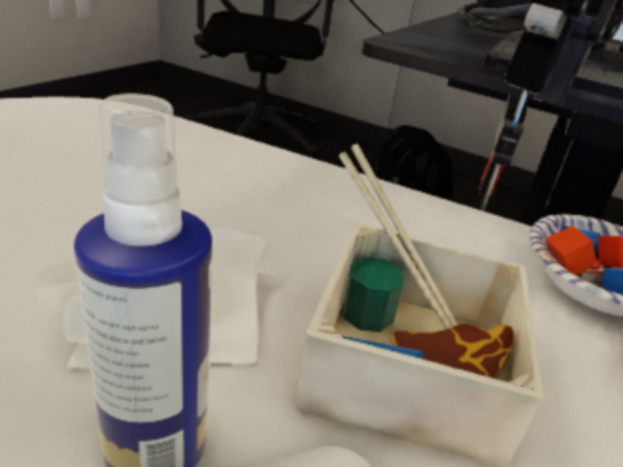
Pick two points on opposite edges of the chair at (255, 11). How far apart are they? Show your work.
Real size ≈ 56.1 cm
Opposite edges: (197, 4), (330, 22)
Size in pixels = sqrt((330 - 197)^2 + (22 - 4)^2) = 134 px
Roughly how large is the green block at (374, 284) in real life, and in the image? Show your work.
Real size ≈ 5.4 cm
Opposite edges: (365, 330), (380, 258)
Size in pixels = sqrt((380 - 365)^2 + (330 - 258)^2) = 74 px
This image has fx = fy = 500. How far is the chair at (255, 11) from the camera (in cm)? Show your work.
Depth = focal length * real size / size in pixels = 500 * 56.1 / 134 = 209.3 cm
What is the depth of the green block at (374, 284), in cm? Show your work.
Depth = focal length * real size / size in pixels = 500 * 5.4 / 74 = 36.5 cm
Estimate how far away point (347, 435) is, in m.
0.299
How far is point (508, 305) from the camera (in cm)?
38.1
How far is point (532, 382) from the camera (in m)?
0.275
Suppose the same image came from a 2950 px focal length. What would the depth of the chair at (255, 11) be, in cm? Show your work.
Depth = focal length * real size / size in pixels = 2950 * 56.1 / 134 = 1235.0 cm
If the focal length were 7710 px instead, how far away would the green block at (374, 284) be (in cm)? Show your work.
Depth = focal length * real size / size in pixels = 7710 * 5.4 / 74 = 562.6 cm
